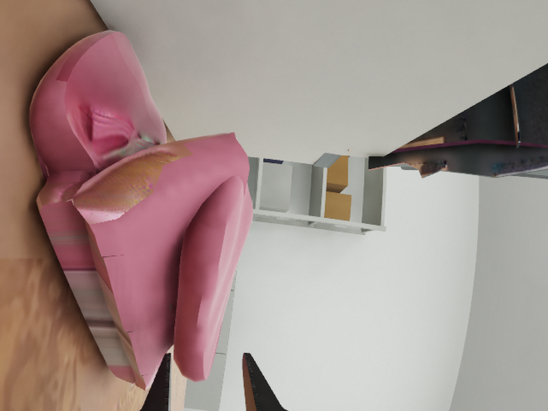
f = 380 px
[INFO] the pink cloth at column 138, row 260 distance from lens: 11 centimeters.
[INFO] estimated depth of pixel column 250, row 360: 12 centimeters.
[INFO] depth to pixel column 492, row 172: 29 centimeters.
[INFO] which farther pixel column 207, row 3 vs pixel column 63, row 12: Pixel column 207, row 3.
